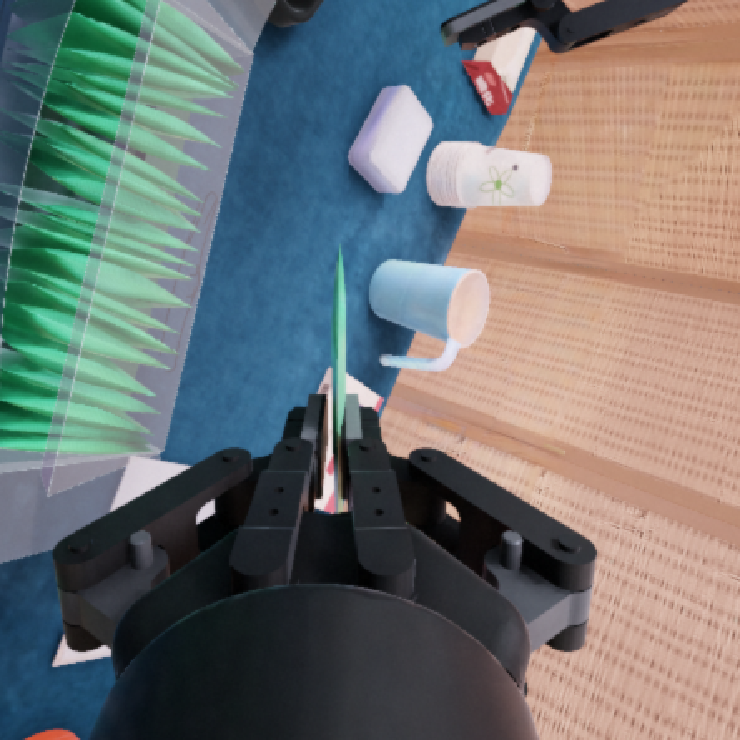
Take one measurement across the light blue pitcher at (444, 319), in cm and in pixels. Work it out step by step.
Actual size ≈ 11.5 cm
Edges: (372, 310), (483, 324)
Size in pixels = √((483 − 372)² + (324 − 310)²) = 112 px
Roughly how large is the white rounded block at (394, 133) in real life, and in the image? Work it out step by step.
Actual size ≈ 9.2 cm
Edges: (370, 182), (414, 94)
Size in pixels = √((414 − 370)² + (182 − 94)²) = 98 px
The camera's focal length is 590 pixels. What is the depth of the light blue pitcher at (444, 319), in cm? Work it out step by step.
Distance from the camera = focal length × actual size / size in pixels = 590 × 11.5 / 112 = 60.6 cm
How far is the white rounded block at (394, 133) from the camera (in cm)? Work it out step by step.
Distance from the camera = focal length × actual size / size in pixels = 590 × 9.2 / 98 = 55.4 cm
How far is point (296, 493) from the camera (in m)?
0.149
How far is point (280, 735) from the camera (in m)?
0.068
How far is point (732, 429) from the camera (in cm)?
99.5
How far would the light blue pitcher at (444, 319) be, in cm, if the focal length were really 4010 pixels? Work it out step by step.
Distance from the camera = focal length × actual size / size in pixels = 4010 × 11.5 / 112 = 411.7 cm
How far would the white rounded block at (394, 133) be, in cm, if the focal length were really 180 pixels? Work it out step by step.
Distance from the camera = focal length × actual size / size in pixels = 180 × 9.2 / 98 = 16.9 cm
